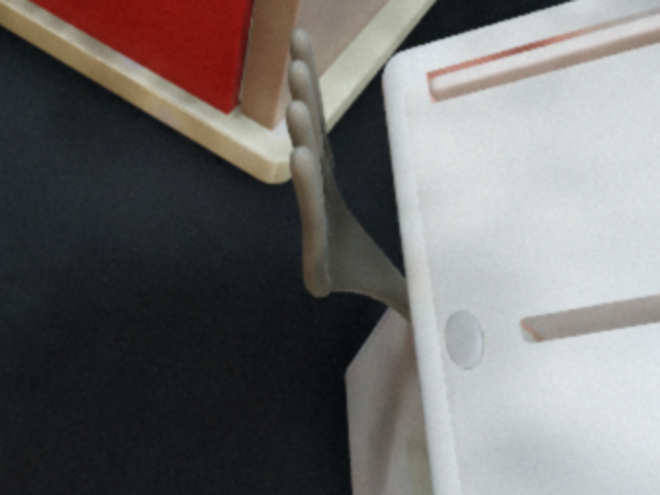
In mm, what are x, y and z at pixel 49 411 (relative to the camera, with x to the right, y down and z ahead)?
(-60, 35, 143)

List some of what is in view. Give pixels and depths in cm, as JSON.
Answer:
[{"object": "toy fork", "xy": [343, 243], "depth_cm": 8.8}]

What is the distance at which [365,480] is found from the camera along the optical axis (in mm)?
135

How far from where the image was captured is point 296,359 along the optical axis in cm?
16.1

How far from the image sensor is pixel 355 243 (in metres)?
0.091

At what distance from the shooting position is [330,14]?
0.169m

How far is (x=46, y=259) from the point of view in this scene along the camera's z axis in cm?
16.0

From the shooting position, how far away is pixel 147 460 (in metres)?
0.142

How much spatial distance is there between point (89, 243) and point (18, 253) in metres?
0.016

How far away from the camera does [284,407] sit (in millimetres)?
155

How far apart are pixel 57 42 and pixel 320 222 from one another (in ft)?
0.500

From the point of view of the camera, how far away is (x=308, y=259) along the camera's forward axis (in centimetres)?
7.1

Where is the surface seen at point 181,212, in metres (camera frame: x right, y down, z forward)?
(-0.040, -0.010, 0.175)

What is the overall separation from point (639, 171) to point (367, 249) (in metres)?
0.045

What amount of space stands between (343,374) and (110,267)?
0.063m
